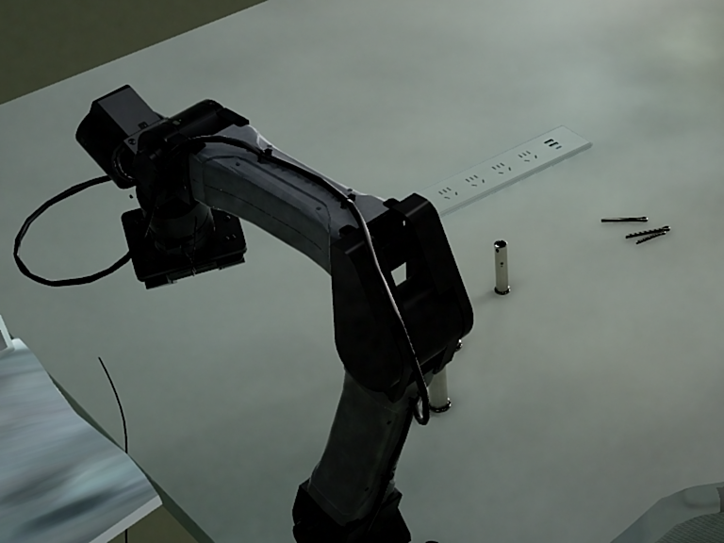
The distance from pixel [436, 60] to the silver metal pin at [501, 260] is 2 feet.
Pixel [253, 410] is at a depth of 7 feet.
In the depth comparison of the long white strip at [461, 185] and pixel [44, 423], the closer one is pixel [44, 423].
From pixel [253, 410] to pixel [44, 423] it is 1 foot.
